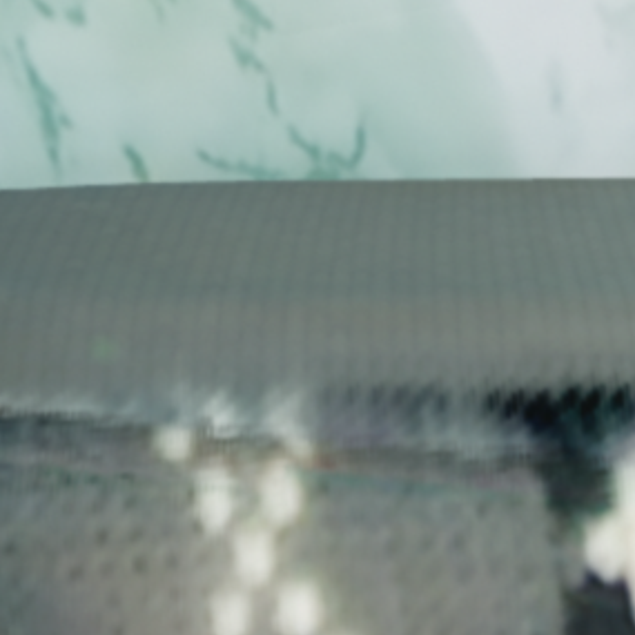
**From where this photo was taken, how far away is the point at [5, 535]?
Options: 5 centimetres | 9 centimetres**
9 centimetres

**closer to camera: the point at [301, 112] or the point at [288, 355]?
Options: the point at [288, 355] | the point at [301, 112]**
the point at [288, 355]

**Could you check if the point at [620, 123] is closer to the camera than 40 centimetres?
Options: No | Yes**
Yes

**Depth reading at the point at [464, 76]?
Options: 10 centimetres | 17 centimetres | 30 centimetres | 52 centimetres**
17 centimetres

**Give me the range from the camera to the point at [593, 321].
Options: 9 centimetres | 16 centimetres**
9 centimetres

